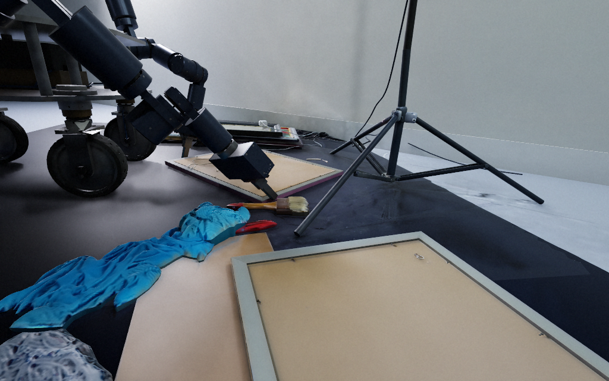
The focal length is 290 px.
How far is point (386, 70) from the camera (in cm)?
136.9
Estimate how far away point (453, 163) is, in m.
1.288
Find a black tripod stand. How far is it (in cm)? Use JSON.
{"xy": [400, 115], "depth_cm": 83.2}
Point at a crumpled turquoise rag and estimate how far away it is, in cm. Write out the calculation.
Location: (216, 230)
Endpoints: (180, 219), (240, 227)
Apparent size = √((240 - 180)² + (227 - 219)²) = 61 px
Actual size ≈ 12.5 cm
Distance from the camera = focal length · actual size / apparent size = 290 · 12.5 / 61 = 59.4 cm
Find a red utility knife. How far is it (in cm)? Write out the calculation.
Location: (246, 228)
Endpoints: (239, 228), (276, 222)
Apparent size = √((276 - 239)² + (228 - 222)²) = 37 px
Actual size ≈ 8.5 cm
Distance from the camera = focal length · actual size / apparent size = 290 · 8.5 / 37 = 66.6 cm
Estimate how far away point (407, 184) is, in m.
0.975
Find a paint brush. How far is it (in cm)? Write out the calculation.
Location: (295, 205)
Endpoints: (226, 206), (308, 206)
Apparent size = 308 - 226 = 82 px
Actual size ≈ 20.1 cm
Distance from the camera = focal length · actual size / apparent size = 290 · 20.1 / 82 = 71.1 cm
